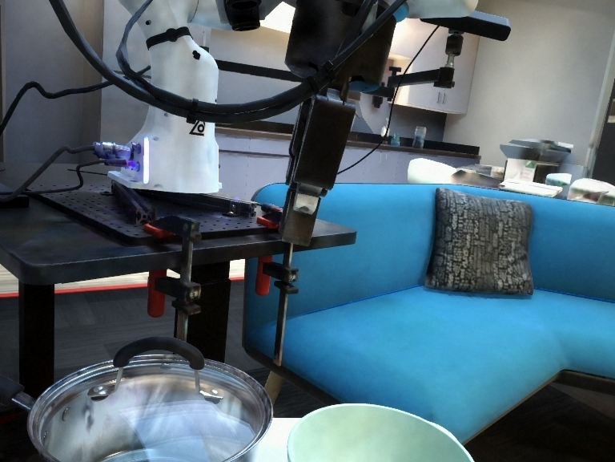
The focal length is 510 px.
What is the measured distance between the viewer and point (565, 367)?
141.8cm

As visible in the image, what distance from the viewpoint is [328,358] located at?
1.171m

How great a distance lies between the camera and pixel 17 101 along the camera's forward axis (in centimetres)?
70.3

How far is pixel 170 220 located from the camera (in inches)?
28.07

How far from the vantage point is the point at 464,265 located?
1693mm

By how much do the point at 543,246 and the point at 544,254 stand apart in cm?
3.0

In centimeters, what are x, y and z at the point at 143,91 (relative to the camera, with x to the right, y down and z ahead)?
(-8.2, -7.0, 25.4)

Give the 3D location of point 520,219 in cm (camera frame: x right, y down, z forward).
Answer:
(75.4, -4.1, 180.5)

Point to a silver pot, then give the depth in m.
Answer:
(29, 404), 0.391 m

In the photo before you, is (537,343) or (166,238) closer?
(166,238)

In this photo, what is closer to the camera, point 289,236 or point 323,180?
point 323,180

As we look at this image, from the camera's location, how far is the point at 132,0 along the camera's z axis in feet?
2.566

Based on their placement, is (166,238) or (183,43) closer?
(166,238)

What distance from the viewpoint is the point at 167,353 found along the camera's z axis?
2.036 m

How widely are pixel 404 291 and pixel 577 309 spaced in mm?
587

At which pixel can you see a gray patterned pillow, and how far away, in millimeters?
(478, 261), 1709 millimeters

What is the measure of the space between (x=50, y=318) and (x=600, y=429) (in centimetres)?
189.4

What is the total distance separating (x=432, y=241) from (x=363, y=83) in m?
1.487

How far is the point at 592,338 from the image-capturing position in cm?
145.8
